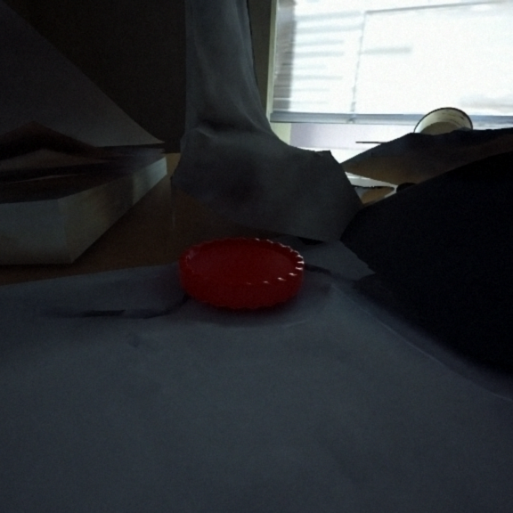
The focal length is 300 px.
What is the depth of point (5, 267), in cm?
8.6
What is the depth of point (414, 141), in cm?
12.9
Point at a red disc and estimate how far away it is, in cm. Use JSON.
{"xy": [223, 264], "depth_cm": 7.8}
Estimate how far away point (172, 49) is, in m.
0.736
